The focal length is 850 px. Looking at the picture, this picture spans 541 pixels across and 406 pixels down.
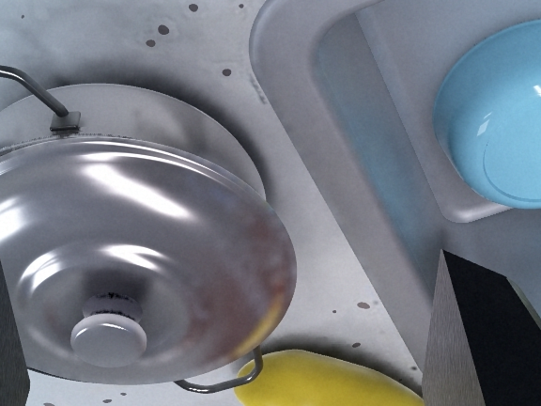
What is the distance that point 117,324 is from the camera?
0.21 m

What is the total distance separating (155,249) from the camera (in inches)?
8.31

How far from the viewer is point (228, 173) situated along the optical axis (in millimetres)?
208

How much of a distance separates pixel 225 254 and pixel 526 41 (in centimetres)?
14.4

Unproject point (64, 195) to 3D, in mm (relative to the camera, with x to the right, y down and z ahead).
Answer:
(-48, -2, 201)

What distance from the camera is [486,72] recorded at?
29.6cm

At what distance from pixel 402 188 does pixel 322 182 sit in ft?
0.16

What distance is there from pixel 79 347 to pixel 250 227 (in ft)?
0.17

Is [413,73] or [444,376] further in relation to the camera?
[413,73]

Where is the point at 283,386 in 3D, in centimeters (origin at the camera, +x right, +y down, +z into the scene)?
(0.4, 6.3, 29.5)

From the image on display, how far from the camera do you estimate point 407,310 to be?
0.30 m

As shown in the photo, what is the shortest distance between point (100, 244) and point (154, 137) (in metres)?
0.03

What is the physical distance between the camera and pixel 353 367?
306mm

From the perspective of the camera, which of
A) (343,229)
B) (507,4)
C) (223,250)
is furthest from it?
(507,4)

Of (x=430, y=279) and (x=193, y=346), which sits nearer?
(x=193, y=346)

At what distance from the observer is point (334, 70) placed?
24.6cm

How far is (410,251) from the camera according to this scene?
0.28 meters

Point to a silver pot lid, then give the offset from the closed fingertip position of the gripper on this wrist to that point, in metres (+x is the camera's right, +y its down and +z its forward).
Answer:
(135, 219), offset (-0.026, -0.012, 0.091)
